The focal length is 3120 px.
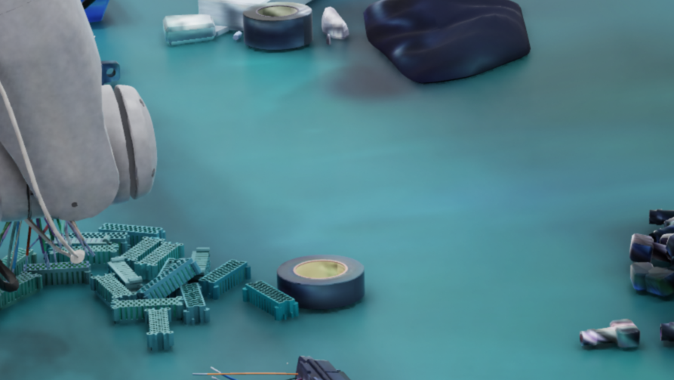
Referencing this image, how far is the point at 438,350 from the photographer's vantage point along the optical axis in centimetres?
215.3

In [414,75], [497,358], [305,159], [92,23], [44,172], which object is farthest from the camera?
[92,23]

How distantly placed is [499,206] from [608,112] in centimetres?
25.5

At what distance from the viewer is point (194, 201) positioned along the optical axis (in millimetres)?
2467

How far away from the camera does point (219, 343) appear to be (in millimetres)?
2177

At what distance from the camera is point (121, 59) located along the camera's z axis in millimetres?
2851

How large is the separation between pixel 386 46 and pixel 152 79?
21.8cm

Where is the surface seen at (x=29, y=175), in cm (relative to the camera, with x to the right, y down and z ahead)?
(-18.7, -0.9, 188.9)

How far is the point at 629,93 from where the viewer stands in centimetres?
270.3

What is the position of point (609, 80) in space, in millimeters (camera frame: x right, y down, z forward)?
(239, -96, 2741)

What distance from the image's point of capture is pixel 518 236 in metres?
2.366

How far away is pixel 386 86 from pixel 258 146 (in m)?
0.194

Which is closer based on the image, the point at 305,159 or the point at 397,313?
the point at 397,313

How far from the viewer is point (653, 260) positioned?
2.309m

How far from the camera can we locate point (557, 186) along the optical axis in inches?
97.37

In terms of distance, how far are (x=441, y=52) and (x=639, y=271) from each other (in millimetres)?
586

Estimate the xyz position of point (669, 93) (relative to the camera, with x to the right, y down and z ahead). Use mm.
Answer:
(287, -83, 2700)

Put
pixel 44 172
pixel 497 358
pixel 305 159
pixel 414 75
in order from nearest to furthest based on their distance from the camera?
pixel 44 172
pixel 497 358
pixel 305 159
pixel 414 75

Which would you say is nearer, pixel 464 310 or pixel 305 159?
pixel 464 310

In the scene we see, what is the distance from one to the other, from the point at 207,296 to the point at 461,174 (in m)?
0.325

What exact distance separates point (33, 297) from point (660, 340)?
0.461 m

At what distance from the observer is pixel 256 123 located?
2.655m

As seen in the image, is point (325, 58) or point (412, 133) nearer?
point (412, 133)
